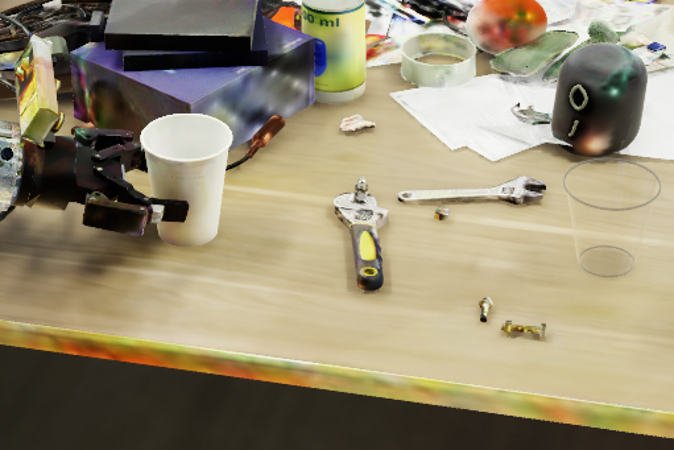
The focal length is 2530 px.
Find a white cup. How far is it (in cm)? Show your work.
Position in the image: (203, 141)
Edge pixels: (185, 113), (185, 246)
Apparent span = 246 − 113 = 133 px
Actual span ≈ 13.1 cm
Depth = focal length × actual span ÷ apparent span = 2530 × 13.1 ÷ 133 = 249.2 cm
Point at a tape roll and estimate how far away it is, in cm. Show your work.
Position in the image: (425, 75)
Edge pixels: (402, 60), (474, 60)
Apparent span = 474 − 402 = 72 px
Actual span ≈ 8.0 cm
Depth = focal length × actual span ÷ apparent span = 2530 × 8.0 ÷ 72 = 281.1 cm
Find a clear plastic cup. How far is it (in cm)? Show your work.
Position in the image: (620, 202)
Edge pixels: (582, 269), (621, 158)
Apparent span = √((621 − 582)² + (269 − 158)²) = 118 px
Actual span ≈ 11.5 cm
Depth = focal length × actual span ÷ apparent span = 2530 × 11.5 ÷ 118 = 246.6 cm
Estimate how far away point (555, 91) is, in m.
2.648
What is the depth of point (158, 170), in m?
2.446
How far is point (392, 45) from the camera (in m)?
2.845
